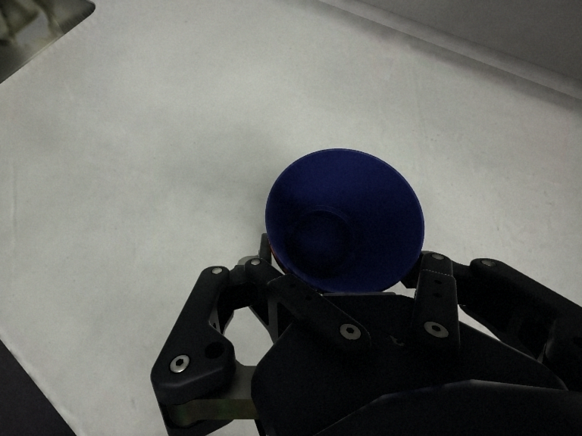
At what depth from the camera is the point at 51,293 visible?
0.22m

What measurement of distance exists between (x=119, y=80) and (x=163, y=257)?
28.2 cm

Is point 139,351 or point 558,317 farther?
point 139,351

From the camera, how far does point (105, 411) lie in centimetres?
19.0

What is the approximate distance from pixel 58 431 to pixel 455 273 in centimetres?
153.3

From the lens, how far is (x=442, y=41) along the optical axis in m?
0.35

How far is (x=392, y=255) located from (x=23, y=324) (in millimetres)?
351

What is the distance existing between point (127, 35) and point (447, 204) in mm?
519

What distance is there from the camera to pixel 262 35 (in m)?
0.35

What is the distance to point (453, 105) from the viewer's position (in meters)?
0.31

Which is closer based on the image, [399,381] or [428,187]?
[399,381]

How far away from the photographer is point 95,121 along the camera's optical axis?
28.8 centimetres

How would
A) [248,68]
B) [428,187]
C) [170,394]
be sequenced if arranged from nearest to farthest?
[170,394], [428,187], [248,68]

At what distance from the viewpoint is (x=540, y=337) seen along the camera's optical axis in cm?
10.1

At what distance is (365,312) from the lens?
8.8 cm

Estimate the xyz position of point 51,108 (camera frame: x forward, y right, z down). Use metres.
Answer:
(0.292, -0.345, -0.158)

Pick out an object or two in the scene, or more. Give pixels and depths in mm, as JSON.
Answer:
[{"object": "blue cup", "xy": [353, 212], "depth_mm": 174}]

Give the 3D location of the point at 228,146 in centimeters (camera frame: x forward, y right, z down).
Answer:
(28.3, -8.2, -9.1)
